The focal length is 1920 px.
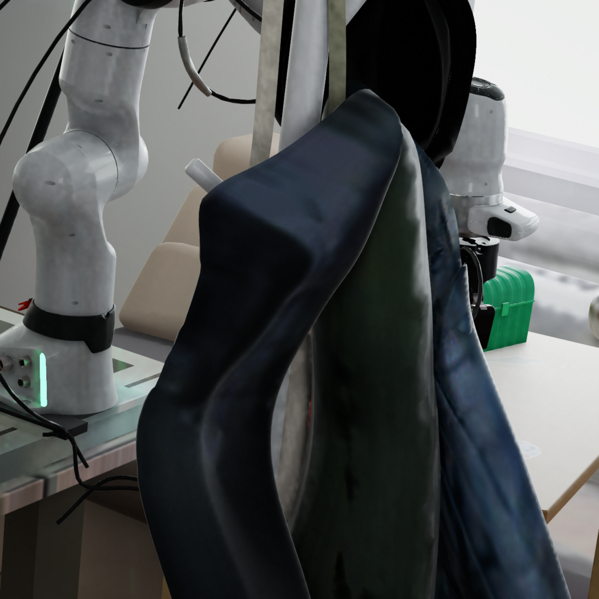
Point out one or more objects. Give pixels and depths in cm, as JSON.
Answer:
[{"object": "dark garment", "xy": [245, 543], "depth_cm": 183.1}]

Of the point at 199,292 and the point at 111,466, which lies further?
the point at 111,466

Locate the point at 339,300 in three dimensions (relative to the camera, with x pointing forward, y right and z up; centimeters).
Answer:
(183.2, 3.8, -0.1)

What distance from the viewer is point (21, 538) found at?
2.668 m

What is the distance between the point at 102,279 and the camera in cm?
264.9

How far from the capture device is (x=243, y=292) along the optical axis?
1743 millimetres

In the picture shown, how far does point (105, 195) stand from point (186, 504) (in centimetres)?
90.7

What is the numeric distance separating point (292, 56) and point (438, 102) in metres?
0.187

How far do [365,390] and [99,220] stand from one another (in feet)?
2.736

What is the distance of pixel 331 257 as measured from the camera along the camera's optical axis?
1.757m

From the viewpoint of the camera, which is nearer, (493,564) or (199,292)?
(199,292)

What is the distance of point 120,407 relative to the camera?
275.0cm

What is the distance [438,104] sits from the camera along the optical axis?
1927 millimetres

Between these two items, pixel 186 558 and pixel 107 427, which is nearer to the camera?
pixel 186 558

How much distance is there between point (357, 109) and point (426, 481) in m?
0.389

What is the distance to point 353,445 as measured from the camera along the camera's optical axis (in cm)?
187.2

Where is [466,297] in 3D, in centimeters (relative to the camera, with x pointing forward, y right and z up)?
(190.4, 16.6, 0.2)

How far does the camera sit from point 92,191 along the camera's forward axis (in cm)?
256.5
